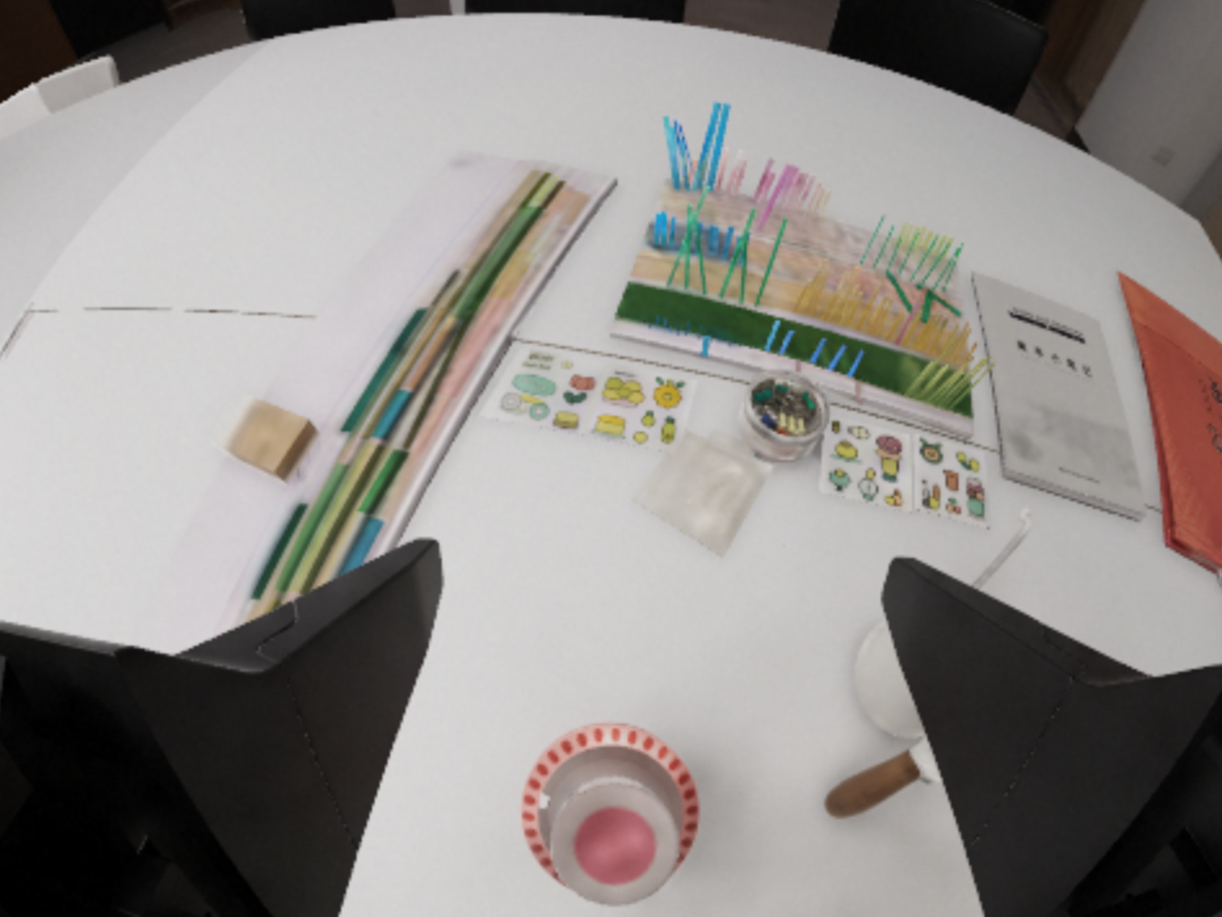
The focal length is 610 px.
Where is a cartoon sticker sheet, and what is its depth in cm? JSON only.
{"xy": [636, 404], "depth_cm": 43.0}
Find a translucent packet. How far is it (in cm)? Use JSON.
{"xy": [714, 476], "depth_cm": 40.6}
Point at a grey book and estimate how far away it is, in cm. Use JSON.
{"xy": [1052, 404], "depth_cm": 43.9}
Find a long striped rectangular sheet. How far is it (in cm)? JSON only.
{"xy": [417, 329], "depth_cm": 44.0}
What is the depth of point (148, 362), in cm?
45.1
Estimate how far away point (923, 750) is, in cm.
26.5
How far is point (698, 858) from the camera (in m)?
0.327
